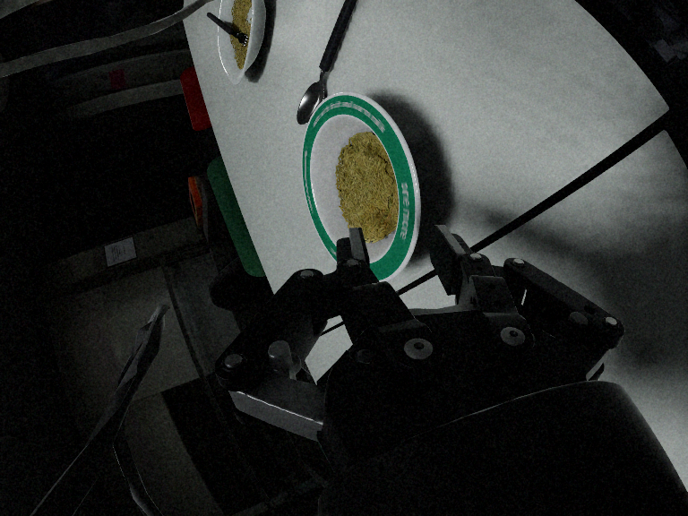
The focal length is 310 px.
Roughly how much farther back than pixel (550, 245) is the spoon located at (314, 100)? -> approx. 17.2 cm
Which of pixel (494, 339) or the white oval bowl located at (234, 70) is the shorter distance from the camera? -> pixel (494, 339)
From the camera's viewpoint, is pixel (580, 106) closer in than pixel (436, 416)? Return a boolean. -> false
